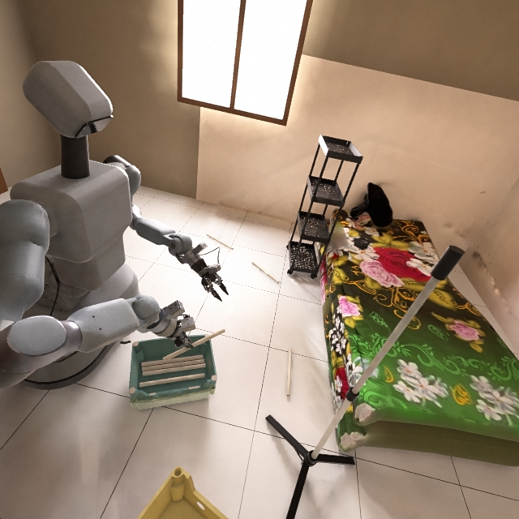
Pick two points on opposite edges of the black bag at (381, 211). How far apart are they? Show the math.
Physical size ~ 25.6 cm
Edges: (364, 201), (393, 218)
Size in pixels = sqrt((393 - 364)**2 + (218 - 201)**2) = 34 px
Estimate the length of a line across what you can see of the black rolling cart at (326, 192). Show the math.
Physical size ~ 87.0 cm
Edges: (303, 272), (343, 139)
Size in pixels = sqrt((343 - 303)**2 + (272 - 139)**2) = 139 px
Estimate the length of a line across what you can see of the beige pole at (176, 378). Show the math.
Physical size ~ 24.6 cm
Edges: (139, 384), (204, 375)
Size in pixels = sqrt((204 - 139)**2 + (384 - 375)**2) = 66 px
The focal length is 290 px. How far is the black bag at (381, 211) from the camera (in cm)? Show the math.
Distance = focal length * physical size / size in pixels = 290 * 25.6 / 34 = 218.4 cm
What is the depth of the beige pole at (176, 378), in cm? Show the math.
Distance = focal length * physical size / size in pixels = 290 * 24.6 / 66 = 108.1 cm
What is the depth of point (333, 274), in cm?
166.4
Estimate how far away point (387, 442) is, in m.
1.09
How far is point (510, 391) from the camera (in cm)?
116.8
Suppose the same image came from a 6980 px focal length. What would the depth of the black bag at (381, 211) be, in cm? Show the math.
Distance = focal length * physical size / size in pixels = 6980 * 25.6 / 34 = 5255.5 cm
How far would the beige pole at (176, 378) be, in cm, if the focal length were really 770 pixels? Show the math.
Distance = focal length * physical size / size in pixels = 770 * 24.6 / 66 = 287.0 cm
